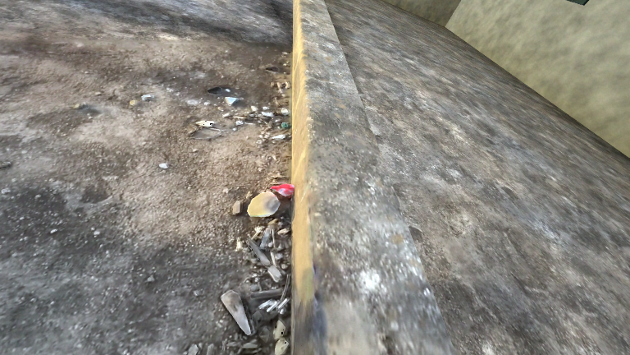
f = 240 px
<question>Tell me the distance from the viewpoint to the spot at (394,292).</question>
<answer>Relative to the camera, the spot at (394,292) sits at a depth of 55.7 centimetres.</answer>
<question>Distance, the pale tapered wedge at (230,297) to the spot at (394,292)?</question>
<answer>The real-world distance between the pale tapered wedge at (230,297) and the spot at (394,292) is approximately 40.0 centimetres.</answer>
<question>What's the distance to the pale yellow stone at (261,206) from the camera position?</question>
<answer>The distance from the camera to the pale yellow stone at (261,206) is 79.2 centimetres.</answer>
<question>Would you say the pale tapered wedge at (230,297) or the spot at (487,164) is farther from the camera?</question>
<answer>Seen from the camera, of the pale tapered wedge at (230,297) and the spot at (487,164) the further one is the spot at (487,164).</answer>
<question>What distance separates the spot at (397,99) from the camera?</question>
<answer>Seen from the camera, the spot at (397,99) lies at a depth of 139.2 centimetres.</answer>
<question>Given the spot at (148,209) and the spot at (166,70), return the one farther from the camera.</question>
<answer>Of the two, the spot at (148,209) and the spot at (166,70), the farther is the spot at (166,70).</answer>
